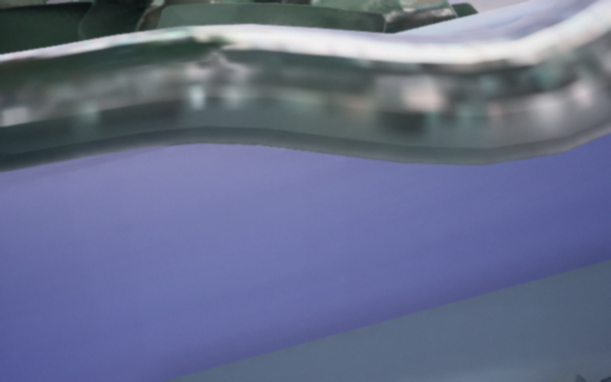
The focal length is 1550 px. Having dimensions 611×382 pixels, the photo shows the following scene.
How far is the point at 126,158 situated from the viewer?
41.9cm

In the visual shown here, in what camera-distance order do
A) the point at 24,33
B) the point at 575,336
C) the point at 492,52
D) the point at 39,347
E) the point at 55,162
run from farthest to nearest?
the point at 24,33 > the point at 575,336 > the point at 39,347 > the point at 492,52 > the point at 55,162

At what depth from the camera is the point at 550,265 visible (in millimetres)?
534

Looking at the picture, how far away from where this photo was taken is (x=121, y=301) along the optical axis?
1.546 ft

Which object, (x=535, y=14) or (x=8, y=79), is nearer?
(x=8, y=79)

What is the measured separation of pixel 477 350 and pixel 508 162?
6.8 centimetres

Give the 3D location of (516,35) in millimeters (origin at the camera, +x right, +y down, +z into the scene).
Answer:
(59, -44, 437)

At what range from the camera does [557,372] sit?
502mm

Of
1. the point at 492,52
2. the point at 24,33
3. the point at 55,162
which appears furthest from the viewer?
the point at 24,33

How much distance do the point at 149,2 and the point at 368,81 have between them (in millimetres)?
179

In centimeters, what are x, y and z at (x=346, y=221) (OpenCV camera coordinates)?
(1.2, 0.9, 47.5)

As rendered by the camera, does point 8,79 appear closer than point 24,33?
Yes

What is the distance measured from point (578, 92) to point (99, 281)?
150 millimetres

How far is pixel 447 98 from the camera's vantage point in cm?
41.5

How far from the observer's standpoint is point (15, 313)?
1.507 feet

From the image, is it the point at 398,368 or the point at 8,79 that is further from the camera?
the point at 398,368

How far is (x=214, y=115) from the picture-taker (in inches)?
15.84

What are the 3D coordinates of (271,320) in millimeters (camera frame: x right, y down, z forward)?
(-11, 42, 506)

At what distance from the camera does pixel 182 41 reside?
41.4 cm

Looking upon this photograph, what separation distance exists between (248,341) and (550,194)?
0.359 feet

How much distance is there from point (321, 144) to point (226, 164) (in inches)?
1.41

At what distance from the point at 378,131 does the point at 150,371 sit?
14.2 cm

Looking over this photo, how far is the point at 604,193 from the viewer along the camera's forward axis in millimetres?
508
